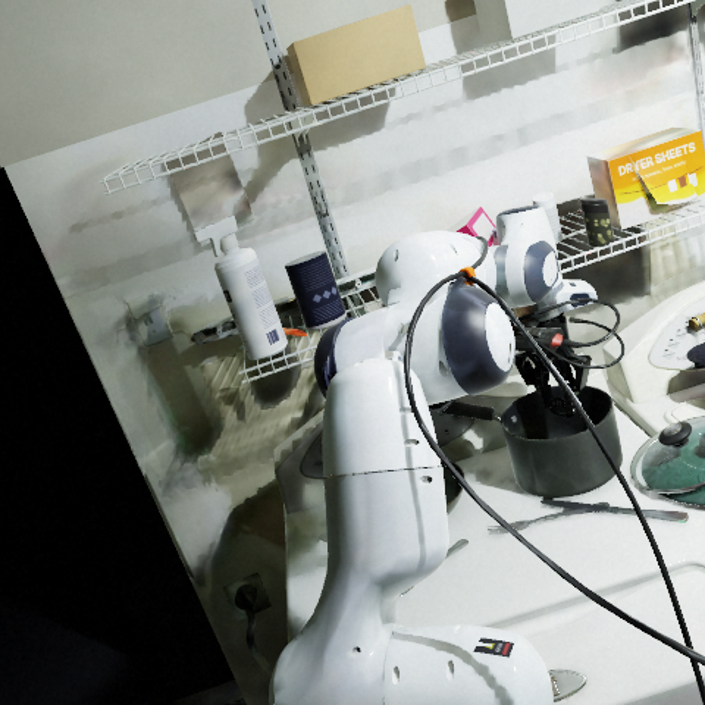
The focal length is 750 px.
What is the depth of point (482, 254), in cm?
83.7
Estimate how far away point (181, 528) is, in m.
1.809
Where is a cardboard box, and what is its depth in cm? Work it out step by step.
Position in the image: (391, 55)
Edge pixels: (295, 76), (418, 36)
Span in the image = sqrt((418 - 295)**2 + (76 - 36)**2) = 129 px
Real span ~ 23.7 cm
Depth = focal length * real span / span in the image = 750 * 23.7 / 129 = 137.8 cm
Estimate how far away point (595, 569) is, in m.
1.071
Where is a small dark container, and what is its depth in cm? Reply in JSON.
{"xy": [604, 232], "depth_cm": 136.6}
